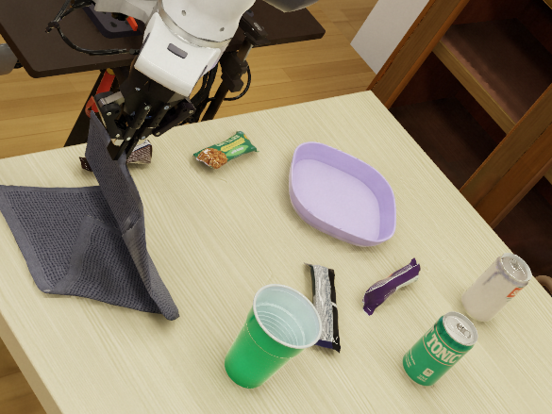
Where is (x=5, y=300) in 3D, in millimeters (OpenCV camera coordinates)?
(-315, 109, 1228)

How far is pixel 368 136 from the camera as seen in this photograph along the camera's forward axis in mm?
1829

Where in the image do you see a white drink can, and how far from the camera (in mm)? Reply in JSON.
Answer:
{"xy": [493, 297], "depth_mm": 1591}

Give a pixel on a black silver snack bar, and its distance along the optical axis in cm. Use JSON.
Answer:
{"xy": [319, 290], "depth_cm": 147.2}

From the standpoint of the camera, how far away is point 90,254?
1.333 meters

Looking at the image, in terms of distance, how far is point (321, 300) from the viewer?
1.464 meters

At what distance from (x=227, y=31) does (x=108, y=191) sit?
1.026 feet

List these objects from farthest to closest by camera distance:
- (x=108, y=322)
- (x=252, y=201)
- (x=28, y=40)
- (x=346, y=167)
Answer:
1. (x=346, y=167)
2. (x=252, y=201)
3. (x=28, y=40)
4. (x=108, y=322)

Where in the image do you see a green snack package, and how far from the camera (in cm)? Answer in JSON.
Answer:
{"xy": [209, 155], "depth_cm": 155.0}

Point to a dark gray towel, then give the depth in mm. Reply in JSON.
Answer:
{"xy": [76, 240], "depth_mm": 1340}

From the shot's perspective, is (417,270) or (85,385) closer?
(85,385)

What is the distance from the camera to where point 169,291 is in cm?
136.4

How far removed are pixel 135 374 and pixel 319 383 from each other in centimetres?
26.1

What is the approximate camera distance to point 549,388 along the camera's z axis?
1.607 metres

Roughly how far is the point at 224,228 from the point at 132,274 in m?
0.192

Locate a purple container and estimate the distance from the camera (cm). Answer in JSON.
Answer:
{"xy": [318, 199], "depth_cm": 163.5}

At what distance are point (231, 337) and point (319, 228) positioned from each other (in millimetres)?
284

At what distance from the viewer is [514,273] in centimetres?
157.6

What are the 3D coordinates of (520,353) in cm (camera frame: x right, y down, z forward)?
(36.7, 22.0, 163.0)

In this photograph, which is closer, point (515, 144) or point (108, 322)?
point (108, 322)

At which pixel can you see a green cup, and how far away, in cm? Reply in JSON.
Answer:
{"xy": [280, 322], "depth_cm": 132.3}

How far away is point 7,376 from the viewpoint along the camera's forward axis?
6.587 ft

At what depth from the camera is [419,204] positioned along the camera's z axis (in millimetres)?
1765
